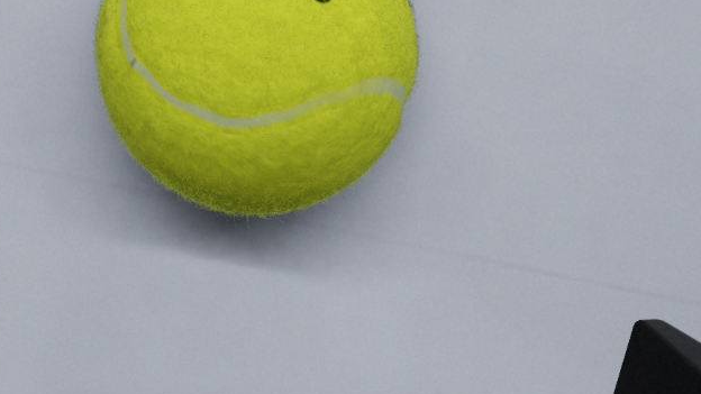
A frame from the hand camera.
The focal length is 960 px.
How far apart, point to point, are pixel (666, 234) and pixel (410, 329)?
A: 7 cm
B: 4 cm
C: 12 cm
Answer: A
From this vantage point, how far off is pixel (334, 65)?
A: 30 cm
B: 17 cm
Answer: B
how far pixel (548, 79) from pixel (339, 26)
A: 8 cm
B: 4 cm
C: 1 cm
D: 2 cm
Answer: A
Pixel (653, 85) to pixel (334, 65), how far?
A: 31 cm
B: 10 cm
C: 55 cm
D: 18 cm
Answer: B
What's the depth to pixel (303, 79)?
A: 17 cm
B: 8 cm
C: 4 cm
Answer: A
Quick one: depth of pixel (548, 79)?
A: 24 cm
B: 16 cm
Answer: A
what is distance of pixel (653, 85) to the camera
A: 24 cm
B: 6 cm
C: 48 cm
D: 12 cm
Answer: A
